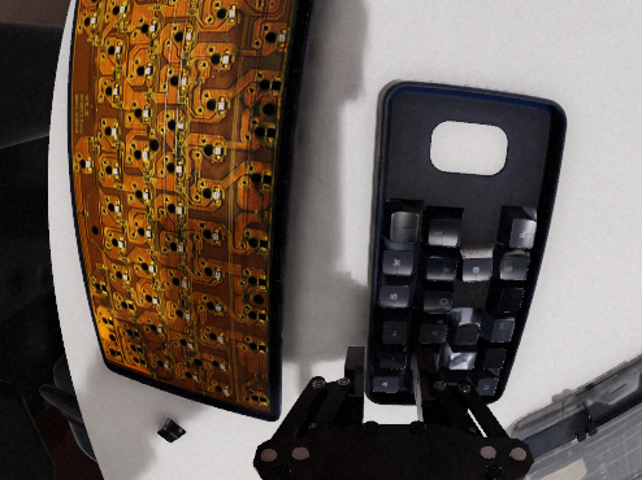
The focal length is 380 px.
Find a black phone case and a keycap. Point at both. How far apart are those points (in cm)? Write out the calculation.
Black phone case: at (412, 180), depth ≈ 16.7 cm
Keycap: at (467, 318), depth ≈ 18.6 cm
Difference in the image plane ≈ 7.2 cm
Depth difference = 18.6 - 16.7 = 1.9 cm
Straight-line distance = √(difference in the image plane² + depth difference²) = √(7.2² + 1.9²) = 7.4 cm
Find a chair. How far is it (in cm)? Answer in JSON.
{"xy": [9, 468], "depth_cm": 45.6}
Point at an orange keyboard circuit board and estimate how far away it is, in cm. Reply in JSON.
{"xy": [95, 191], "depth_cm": 15.6}
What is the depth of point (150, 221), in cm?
16.0
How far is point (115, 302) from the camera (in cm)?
18.1
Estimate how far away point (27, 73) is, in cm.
21.9
